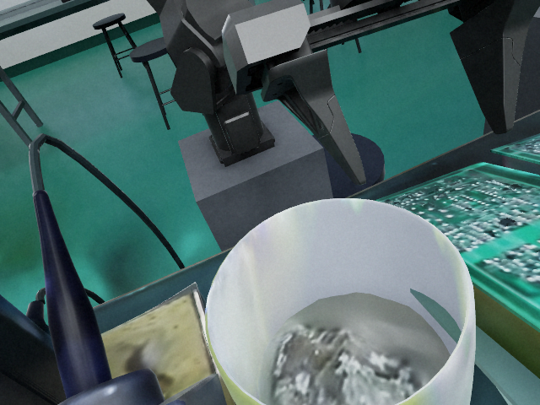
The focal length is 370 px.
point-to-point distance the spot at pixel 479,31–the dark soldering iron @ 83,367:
26.2 cm
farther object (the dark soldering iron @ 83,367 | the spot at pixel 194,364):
the spot at pixel 194,364
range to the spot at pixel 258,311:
18.8 cm
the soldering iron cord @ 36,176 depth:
19.2 cm
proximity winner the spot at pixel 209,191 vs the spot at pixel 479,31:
the spot at pixel 479,31
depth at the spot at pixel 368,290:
20.6 cm
